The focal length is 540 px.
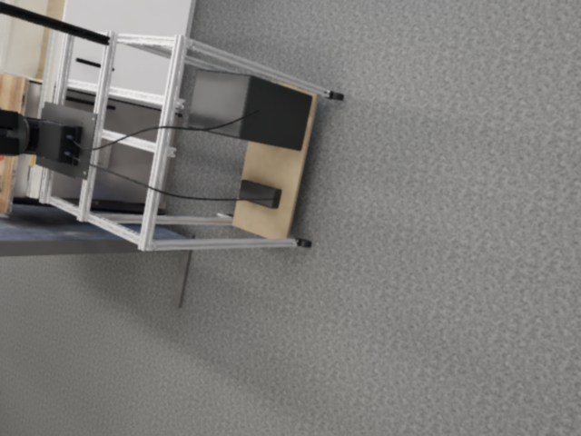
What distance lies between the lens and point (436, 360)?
4.547 feet

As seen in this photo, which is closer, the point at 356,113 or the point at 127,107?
the point at 356,113

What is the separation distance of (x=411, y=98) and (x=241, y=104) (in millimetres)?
458

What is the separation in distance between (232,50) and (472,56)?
84.8 cm

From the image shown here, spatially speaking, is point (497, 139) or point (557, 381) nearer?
point (557, 381)

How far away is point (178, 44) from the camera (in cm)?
111.4

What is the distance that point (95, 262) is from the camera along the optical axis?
2.346 metres

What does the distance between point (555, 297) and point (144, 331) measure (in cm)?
150.2

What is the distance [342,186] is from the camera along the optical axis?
1.573m

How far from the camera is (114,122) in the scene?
1.795m

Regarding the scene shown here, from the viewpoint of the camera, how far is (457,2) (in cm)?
137.3

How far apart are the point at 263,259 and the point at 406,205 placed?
0.527m

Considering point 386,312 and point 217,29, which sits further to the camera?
point 217,29

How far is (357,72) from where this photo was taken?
1551 millimetres

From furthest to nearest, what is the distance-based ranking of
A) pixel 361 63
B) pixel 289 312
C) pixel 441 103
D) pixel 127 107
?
pixel 127 107
pixel 289 312
pixel 361 63
pixel 441 103

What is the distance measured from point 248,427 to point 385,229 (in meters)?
0.821

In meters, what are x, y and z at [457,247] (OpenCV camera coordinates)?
(0.418, 0.074, 1.359)

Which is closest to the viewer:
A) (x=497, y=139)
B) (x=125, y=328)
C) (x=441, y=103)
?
(x=497, y=139)

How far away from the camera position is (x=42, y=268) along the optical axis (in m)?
2.628

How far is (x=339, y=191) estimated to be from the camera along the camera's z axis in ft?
5.185

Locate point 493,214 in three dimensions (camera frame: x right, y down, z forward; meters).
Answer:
(0.489, -0.008, 1.305)

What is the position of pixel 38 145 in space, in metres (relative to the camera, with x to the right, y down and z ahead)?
(-0.630, -0.180, 1.355)

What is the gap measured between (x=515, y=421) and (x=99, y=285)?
67.80 inches
